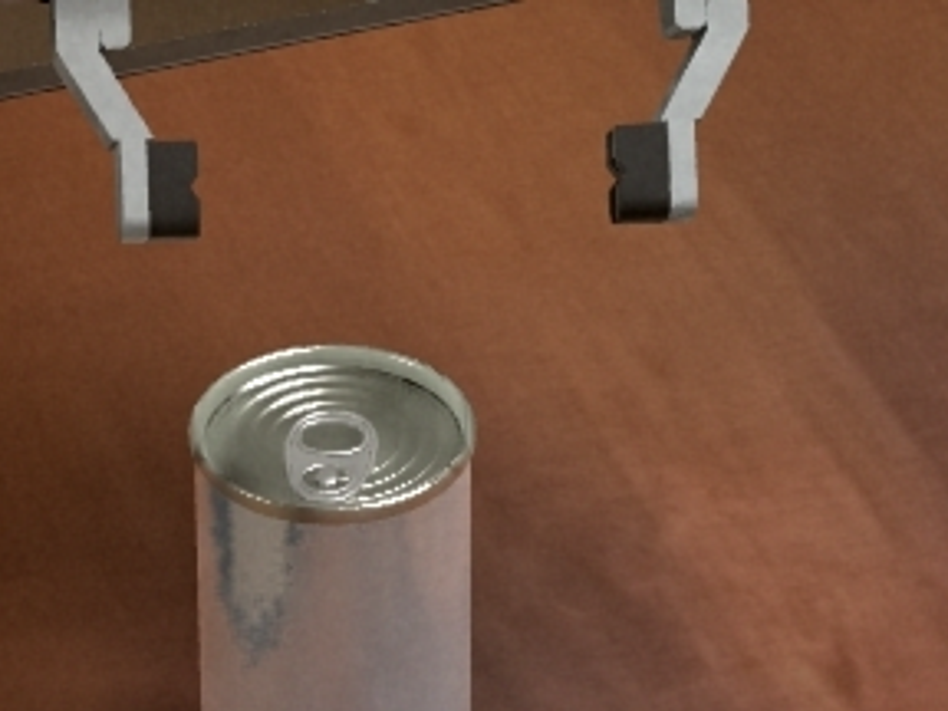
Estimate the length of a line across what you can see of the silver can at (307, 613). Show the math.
Actual span: about 5.1 cm
Endpoints: (198, 613), (469, 613)
Span in pixels = 469 - 198 = 271 px
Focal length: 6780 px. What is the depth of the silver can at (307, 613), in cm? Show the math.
Depth = focal length * actual span / span in pixels = 6780 * 5.1 / 271 = 127.6 cm
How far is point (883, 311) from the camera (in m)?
1.45
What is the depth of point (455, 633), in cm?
128.1
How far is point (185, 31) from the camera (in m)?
2.93
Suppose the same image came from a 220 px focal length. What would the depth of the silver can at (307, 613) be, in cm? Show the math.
Depth = focal length * actual span / span in pixels = 220 * 5.1 / 271 = 4.1 cm
